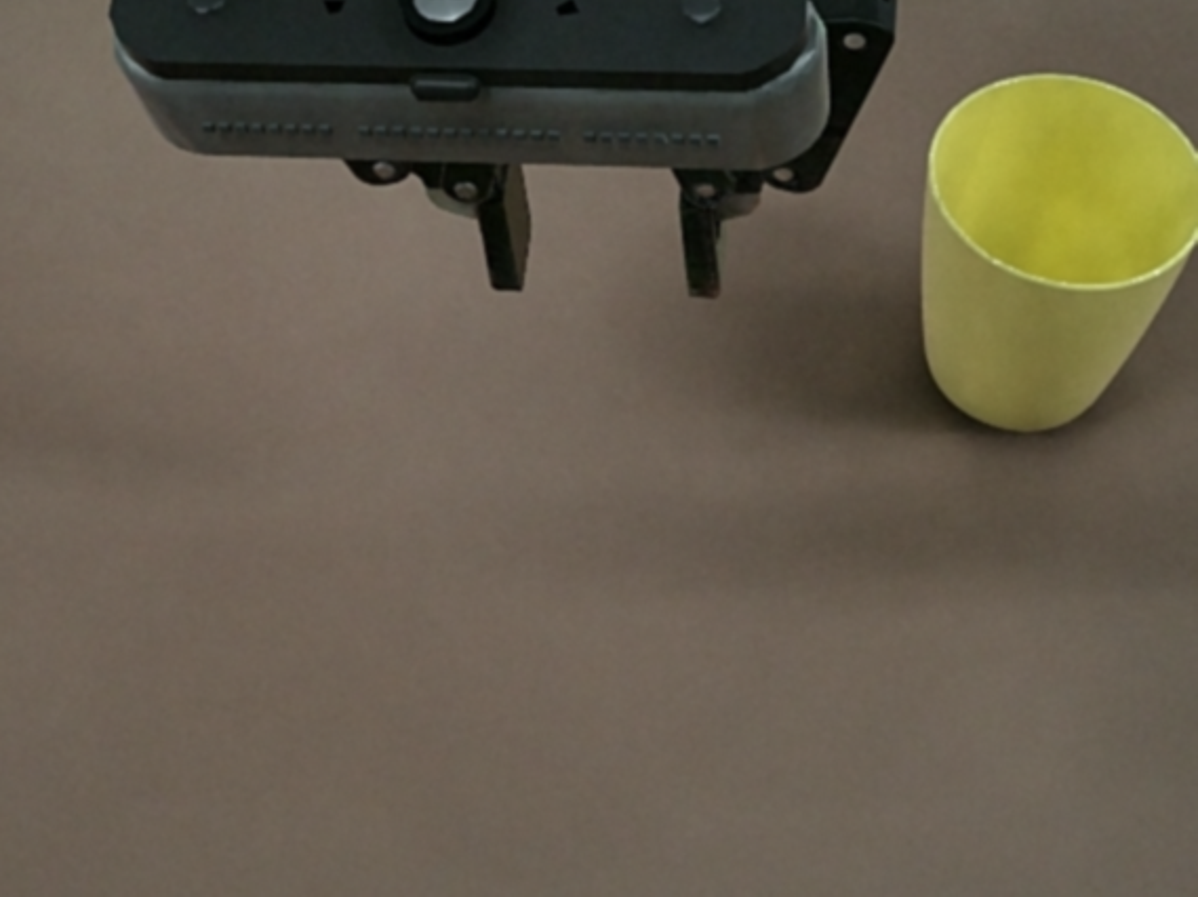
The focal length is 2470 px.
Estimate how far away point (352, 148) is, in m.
0.432
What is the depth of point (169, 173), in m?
0.785
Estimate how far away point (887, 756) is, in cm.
66.4
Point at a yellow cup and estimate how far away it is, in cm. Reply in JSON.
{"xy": [1013, 276], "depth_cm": 65.6}
